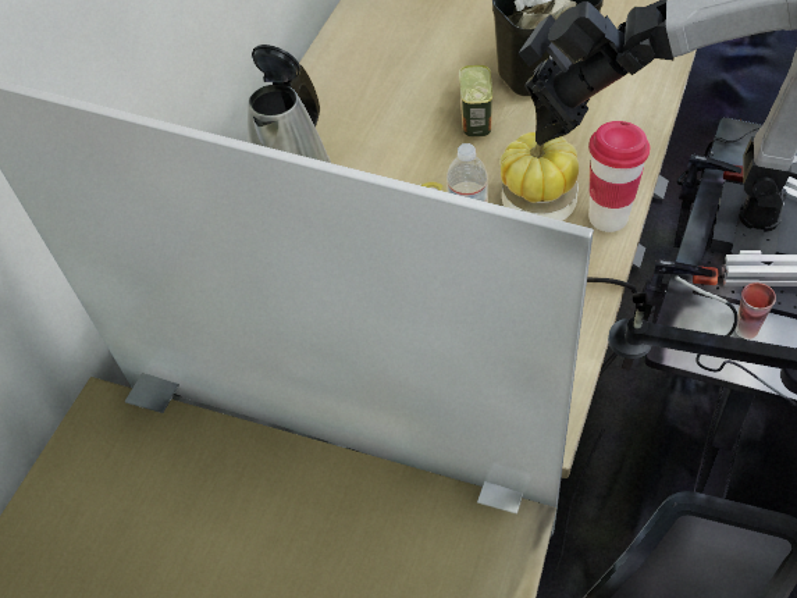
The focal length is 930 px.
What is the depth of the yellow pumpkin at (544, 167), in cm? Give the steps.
Actual size ≈ 12.8 cm
Edges: (500, 167), (578, 167)
Size in the image = 578 - 500 = 78 px
Distance from the camera = focal length * actual size / size in the image = 930 * 12.8 / 78 = 152.6 cm
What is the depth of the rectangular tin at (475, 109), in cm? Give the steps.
Actual size ≈ 12.5 cm
Edges: (475, 65), (475, 135)
Size in the image = 135 - 65 = 70 px
Distance from the camera = focal length * actual size / size in the image = 930 * 12.5 / 70 = 166.1 cm
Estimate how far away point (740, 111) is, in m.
2.844
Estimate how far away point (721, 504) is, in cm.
101.1
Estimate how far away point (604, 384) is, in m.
2.313
